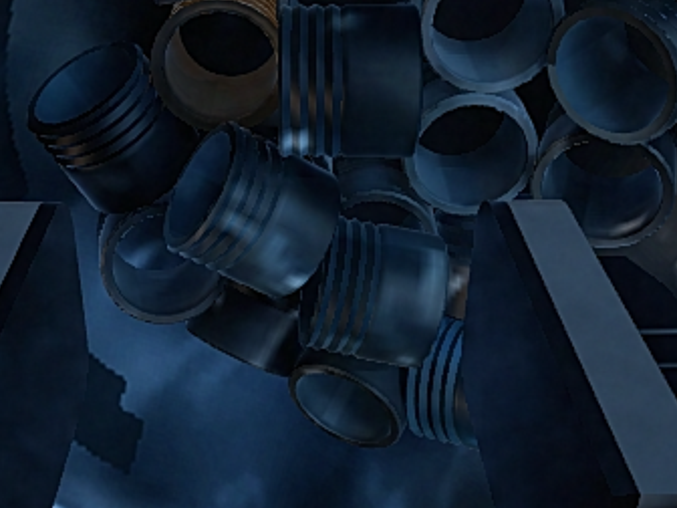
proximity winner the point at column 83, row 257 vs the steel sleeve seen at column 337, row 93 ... The steel sleeve seen at column 337, row 93.
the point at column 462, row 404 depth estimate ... 20.7 centimeters.
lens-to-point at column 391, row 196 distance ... 20.8 centimeters.
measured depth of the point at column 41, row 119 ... 19.7 centimeters.
